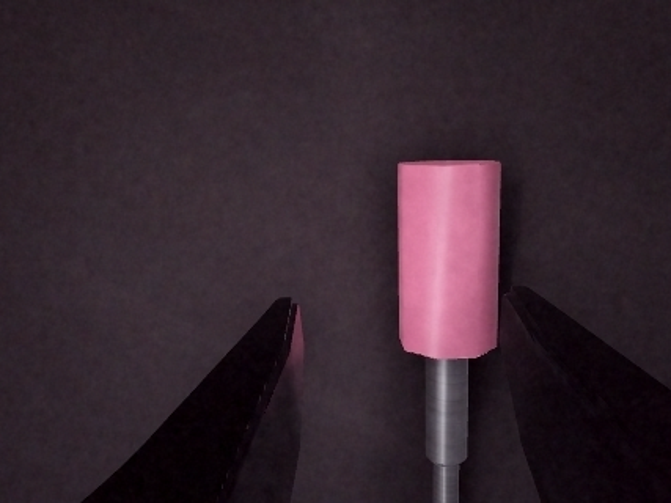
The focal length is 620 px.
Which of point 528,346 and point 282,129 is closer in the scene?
point 528,346

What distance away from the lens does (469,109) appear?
12.1 centimetres

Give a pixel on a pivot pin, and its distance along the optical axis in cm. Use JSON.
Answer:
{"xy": [459, 223], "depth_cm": 10.3}

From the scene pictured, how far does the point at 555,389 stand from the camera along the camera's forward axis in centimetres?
6.7

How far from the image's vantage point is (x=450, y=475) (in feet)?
0.388

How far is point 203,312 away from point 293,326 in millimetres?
49

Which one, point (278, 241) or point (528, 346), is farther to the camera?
point (278, 241)

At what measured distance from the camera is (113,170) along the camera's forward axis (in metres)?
0.120

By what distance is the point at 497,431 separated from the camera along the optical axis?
127 mm

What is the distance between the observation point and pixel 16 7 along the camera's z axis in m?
0.117

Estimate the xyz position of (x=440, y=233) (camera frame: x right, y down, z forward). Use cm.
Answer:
(1.8, -0.3, 10.4)

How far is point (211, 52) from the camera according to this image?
0.389ft

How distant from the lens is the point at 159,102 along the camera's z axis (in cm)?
11.9

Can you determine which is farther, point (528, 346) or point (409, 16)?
point (409, 16)

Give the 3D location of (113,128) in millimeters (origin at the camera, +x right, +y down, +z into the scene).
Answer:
(-43, -24, 119)

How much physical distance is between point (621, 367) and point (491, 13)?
80 mm

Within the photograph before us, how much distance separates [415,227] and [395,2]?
0.150ft

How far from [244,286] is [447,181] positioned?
0.046 meters
